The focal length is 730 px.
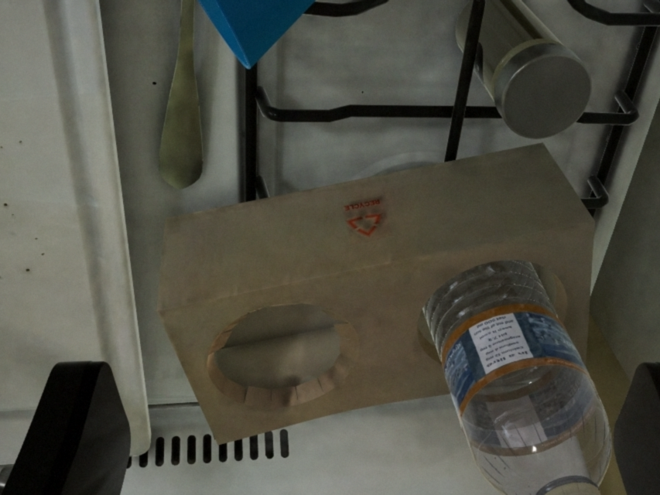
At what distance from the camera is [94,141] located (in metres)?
0.362

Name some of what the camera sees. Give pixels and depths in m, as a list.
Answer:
- stove grate (373, 110): 0.396 m
- cardboard box (249, 275): 0.364 m
- metal spoon (184, 145): 0.411 m

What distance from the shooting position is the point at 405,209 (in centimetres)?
38.3

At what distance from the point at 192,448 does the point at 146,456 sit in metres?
0.031

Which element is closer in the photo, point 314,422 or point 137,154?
point 137,154

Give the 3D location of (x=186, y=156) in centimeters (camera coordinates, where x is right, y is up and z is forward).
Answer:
(-8.1, 5.1, 41.7)

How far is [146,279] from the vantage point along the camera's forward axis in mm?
473

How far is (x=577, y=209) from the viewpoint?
362 mm

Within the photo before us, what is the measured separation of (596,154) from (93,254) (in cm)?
31.3

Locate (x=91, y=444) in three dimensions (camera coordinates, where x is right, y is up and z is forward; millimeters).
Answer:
(-33, -27, 102)

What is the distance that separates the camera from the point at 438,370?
1.339 ft

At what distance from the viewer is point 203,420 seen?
0.536m

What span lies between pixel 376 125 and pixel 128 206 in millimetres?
157

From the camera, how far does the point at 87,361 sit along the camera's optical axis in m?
0.108

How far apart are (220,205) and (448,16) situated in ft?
0.567

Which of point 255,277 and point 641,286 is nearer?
point 255,277

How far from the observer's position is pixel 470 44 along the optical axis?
1.222 ft
